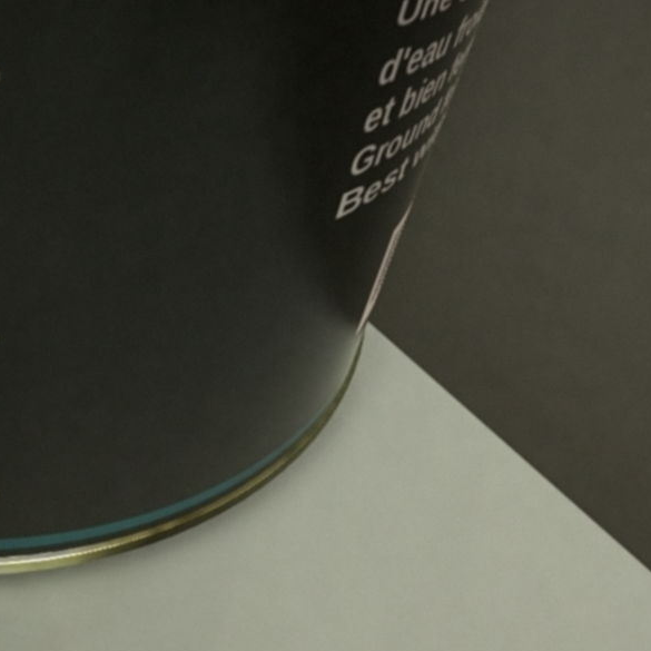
Give me the depth of the spot at (267, 635). [cm] Answer: ~16.1 cm.
Give me the range from the camera to the spot at (169, 132). [cm] Answer: ~10.3 cm.
what depth is the spot at (509, 568) at
[cm] Answer: ~18.2 cm.
How far are the spot at (509, 568) and the spot at (299, 553) from each other? [cm] Answer: ~4.2 cm.
The spot at (633, 516) is how far from the camera? [cm] Answer: ~26.7 cm.
which is nearer, the spot at (431, 267) or the spot at (299, 553) Answer: The spot at (299, 553).
How far off is the spot at (335, 497) from whoever took this picture? [cm] Answer: ~18.4 cm.
How far is it from the spot at (267, 635) over to the spot at (169, 132)? [cm] Answer: ~9.5 cm.
